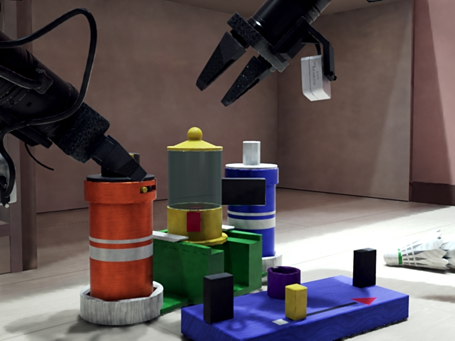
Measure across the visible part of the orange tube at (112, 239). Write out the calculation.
Actual size ≈ 7.1 cm
Endpoints: (89, 240), (152, 239)
Size in the image = sqrt((152 - 89)^2 + (240 - 239)^2) = 63 px
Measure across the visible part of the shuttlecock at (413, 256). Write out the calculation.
Actual size ≈ 8.8 cm
Endpoints: (387, 263), (442, 249)
Size in the image = sqrt((442 - 387)^2 + (263 - 249)^2) = 57 px
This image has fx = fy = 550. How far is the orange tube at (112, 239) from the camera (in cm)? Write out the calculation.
Distance = focal length * actual size / size in the image = 550 * 7.1 / 63 = 62.0 cm
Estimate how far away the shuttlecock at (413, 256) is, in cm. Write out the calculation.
Distance = focal length * actual size / size in the image = 550 * 8.8 / 57 = 84.9 cm
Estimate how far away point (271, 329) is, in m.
0.515
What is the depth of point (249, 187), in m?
0.732
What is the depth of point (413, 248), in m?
0.853
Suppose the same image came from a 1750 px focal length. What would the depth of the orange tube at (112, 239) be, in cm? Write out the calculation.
Distance = focal length * actual size / size in the image = 1750 * 7.1 / 63 = 197.2 cm
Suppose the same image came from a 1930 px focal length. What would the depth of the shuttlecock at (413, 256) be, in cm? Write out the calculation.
Distance = focal length * actual size / size in the image = 1930 * 8.8 / 57 = 298.0 cm
